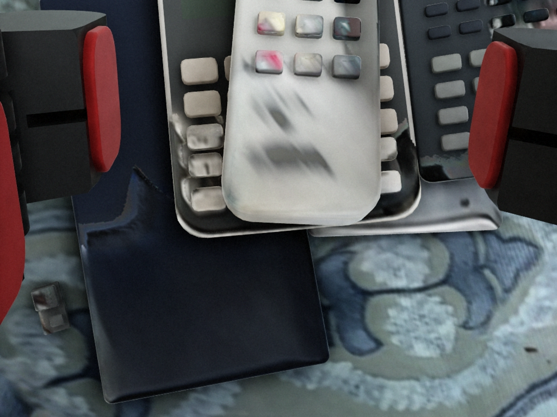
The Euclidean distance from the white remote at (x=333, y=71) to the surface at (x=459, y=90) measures 2.1 inches.
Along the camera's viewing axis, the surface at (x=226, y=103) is 7.8 inches out.
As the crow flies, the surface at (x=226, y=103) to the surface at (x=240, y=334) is 3.1 inches.
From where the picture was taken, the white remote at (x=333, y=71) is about 6.7 inches away.
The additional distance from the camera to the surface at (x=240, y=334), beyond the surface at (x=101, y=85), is 2.5 inches.
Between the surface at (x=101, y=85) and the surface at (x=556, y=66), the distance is 4.0 inches.
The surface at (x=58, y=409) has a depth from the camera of 8.5 inches.
